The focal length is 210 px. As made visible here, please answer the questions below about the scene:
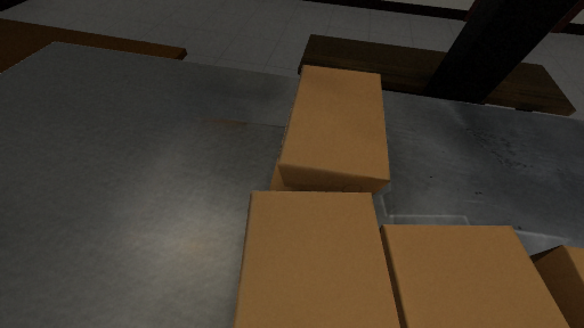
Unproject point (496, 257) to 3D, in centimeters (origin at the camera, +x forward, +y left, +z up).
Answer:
(13.7, -13.1, -6.0)

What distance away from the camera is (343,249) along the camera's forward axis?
13.8 cm

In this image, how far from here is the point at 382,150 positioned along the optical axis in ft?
0.602

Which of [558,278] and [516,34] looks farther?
[516,34]

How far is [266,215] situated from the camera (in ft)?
0.489

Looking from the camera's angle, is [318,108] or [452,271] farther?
[318,108]

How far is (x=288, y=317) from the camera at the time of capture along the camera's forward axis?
117 mm

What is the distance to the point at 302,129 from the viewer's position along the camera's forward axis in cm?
19.5

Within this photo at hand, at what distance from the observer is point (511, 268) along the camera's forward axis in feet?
0.439

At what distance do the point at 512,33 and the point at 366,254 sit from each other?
2.445ft

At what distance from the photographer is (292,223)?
0.480 feet

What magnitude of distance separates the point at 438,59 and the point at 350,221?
1193 mm

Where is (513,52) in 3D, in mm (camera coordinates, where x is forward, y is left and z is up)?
(563, -585, 293)

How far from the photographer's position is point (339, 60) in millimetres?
977

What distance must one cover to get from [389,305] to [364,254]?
2.9cm

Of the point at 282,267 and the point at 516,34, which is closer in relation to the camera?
the point at 282,267

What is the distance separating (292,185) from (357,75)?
0.482 feet

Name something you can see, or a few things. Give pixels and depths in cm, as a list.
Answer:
- carton [350, 147]: 18.5 cm
